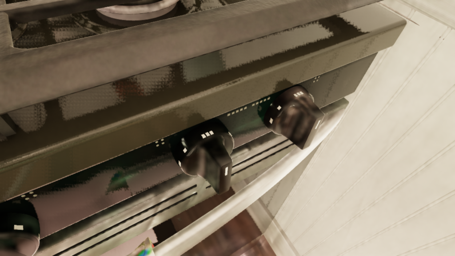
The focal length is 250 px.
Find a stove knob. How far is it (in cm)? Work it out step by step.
Position in the image: (200, 152)
Edges: (184, 135), (232, 166)
Span in pixels = √((232 - 184)² + (166 - 135)²) = 57 px
Actual span ≈ 4.5 cm
Distance from the camera = focal length × actual span / span in pixels = 250 × 4.5 / 57 = 19.7 cm
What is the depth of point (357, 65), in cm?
27.9
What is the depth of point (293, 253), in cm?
80.4
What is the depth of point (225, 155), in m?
0.188
